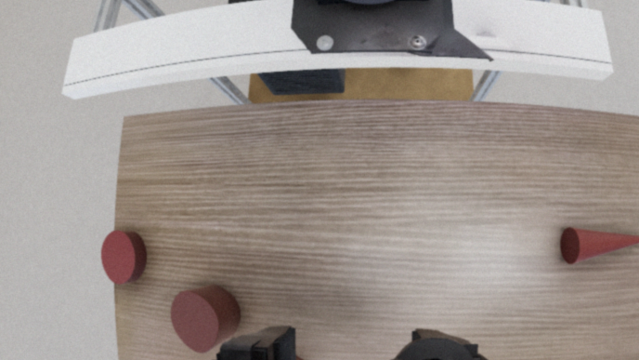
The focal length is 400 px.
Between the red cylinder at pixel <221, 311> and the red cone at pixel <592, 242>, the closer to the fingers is the red cylinder.
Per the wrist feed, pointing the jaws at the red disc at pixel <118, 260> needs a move up.
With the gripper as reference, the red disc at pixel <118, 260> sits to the left.
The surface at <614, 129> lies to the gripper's right.
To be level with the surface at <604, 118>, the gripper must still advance 0.074 m.
